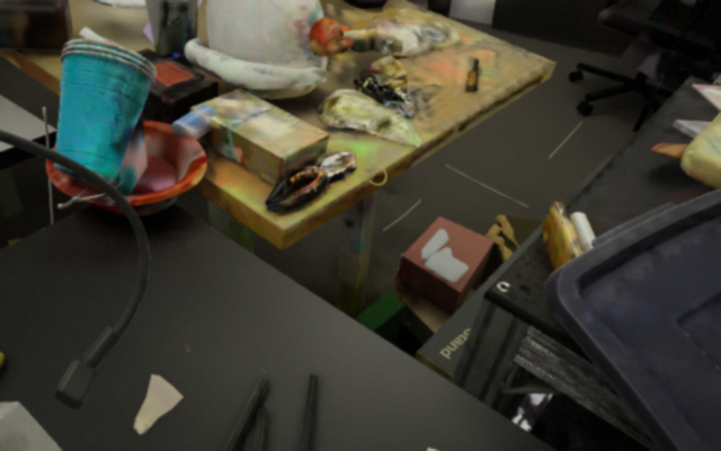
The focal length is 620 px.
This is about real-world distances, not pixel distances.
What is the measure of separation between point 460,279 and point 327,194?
848mm

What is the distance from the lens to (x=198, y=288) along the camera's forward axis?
63.7 cm

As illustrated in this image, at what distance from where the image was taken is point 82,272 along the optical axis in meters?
0.63

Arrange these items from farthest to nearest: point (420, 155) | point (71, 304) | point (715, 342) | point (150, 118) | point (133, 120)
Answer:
1. point (420, 155)
2. point (150, 118)
3. point (133, 120)
4. point (71, 304)
5. point (715, 342)

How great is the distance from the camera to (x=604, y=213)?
0.71m

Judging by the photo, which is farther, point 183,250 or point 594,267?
point 183,250

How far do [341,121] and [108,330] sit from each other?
63.8cm

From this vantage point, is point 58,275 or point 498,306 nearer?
point 498,306

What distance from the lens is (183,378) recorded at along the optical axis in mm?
551

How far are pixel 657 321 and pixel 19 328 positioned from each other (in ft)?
1.85

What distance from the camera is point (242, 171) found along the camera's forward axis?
76.5cm

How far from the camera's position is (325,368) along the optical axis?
58.2 centimetres

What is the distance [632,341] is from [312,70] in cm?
55.4

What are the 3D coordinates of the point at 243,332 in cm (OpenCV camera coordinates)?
(-11.3, 10.4, 60.1)

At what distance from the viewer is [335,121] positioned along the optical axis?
88.0 centimetres

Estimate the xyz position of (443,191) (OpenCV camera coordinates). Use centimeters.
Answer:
(28.9, -12.0, 215.9)

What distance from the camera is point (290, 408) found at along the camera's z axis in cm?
54.2
